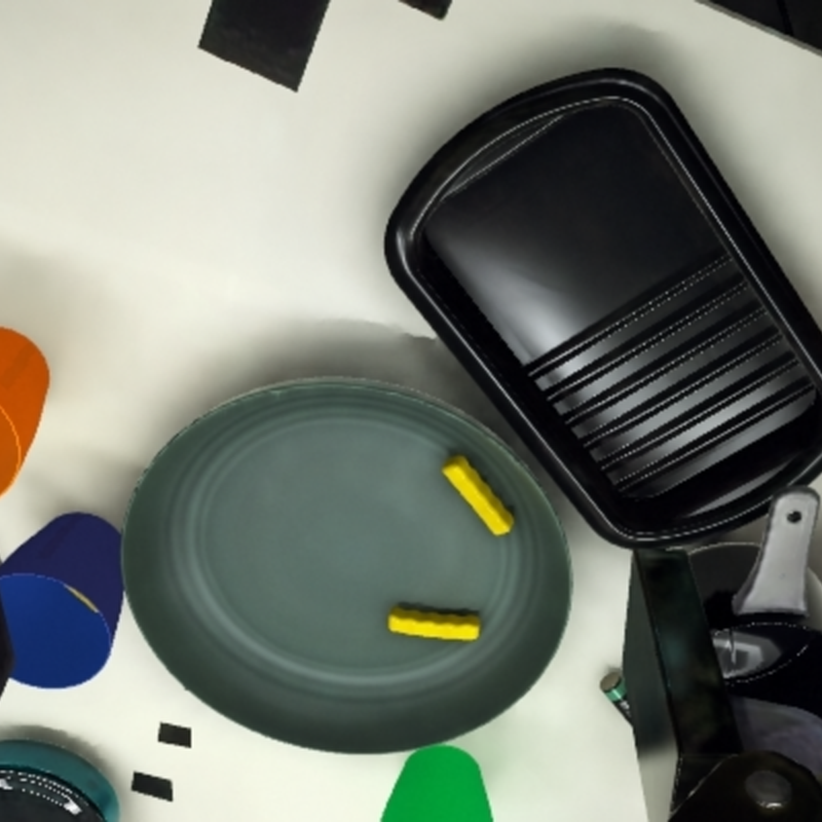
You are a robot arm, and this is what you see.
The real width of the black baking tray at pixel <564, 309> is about 15.3 centimeters.
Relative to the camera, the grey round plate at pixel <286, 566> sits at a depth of 68.8 centimeters.
